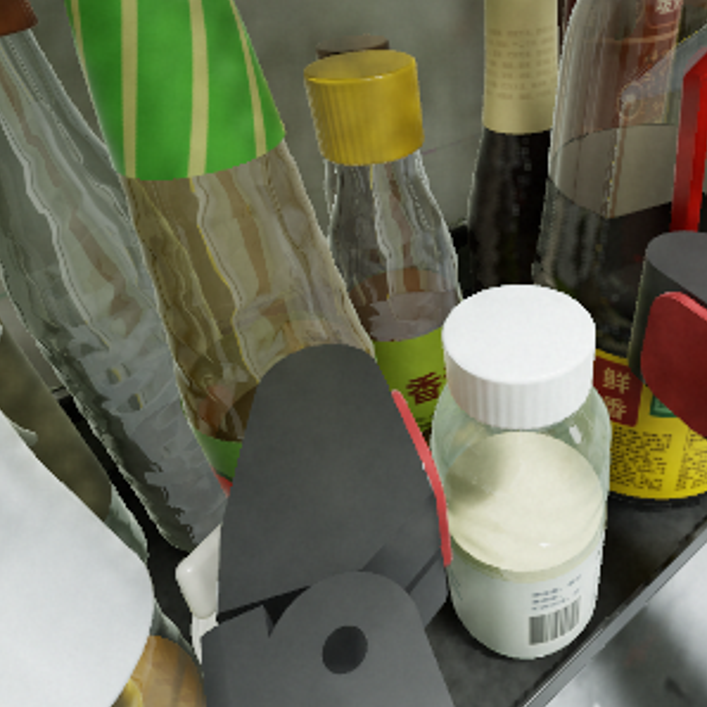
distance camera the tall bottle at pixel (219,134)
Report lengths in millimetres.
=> 128 millimetres.
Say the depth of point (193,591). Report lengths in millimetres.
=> 131 millimetres from the camera.
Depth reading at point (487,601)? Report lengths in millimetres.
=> 178 millimetres, roughly.
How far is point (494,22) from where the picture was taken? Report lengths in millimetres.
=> Looks like 205 millimetres.
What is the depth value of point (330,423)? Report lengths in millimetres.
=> Depth: 115 millimetres.
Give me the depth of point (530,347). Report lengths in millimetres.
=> Estimated at 131 millimetres.
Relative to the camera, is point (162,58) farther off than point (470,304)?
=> Nope.
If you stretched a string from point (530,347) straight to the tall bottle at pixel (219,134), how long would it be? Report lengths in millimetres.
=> I get 82 millimetres.
